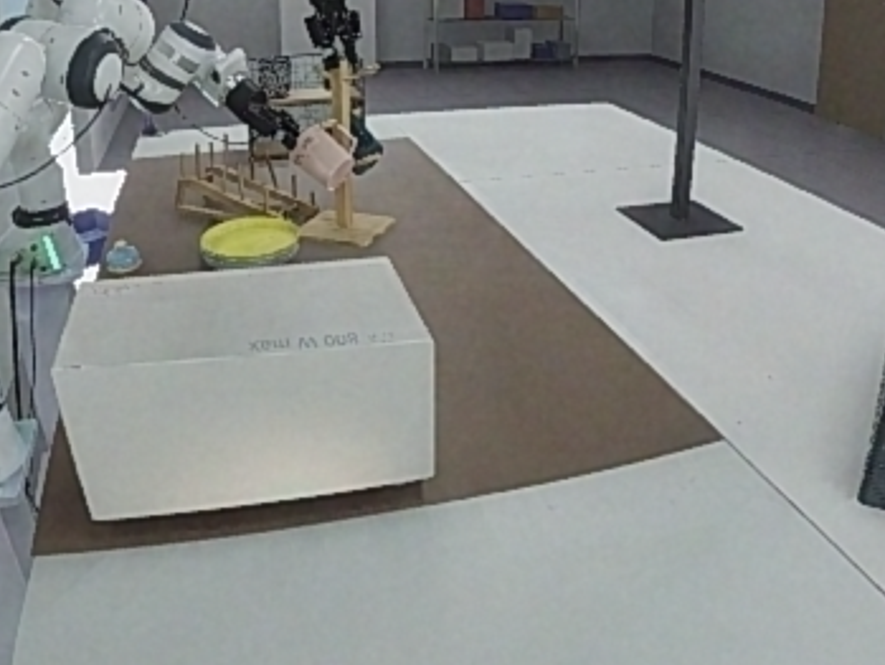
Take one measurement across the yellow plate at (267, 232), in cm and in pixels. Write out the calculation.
Real size ≈ 18.7 cm
Edge pixels: (200, 239), (299, 239)
Size in pixels = 299 - 200 = 99 px
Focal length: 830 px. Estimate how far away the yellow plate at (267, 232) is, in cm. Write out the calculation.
Depth = focal length * real size / size in pixels = 830 * 18.7 / 99 = 156.8 cm
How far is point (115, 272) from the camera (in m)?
1.40
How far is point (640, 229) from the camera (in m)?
1.65
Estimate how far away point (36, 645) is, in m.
0.60
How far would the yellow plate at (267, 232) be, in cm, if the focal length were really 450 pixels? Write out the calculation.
Depth = focal length * real size / size in pixels = 450 * 18.7 / 99 = 85.0 cm
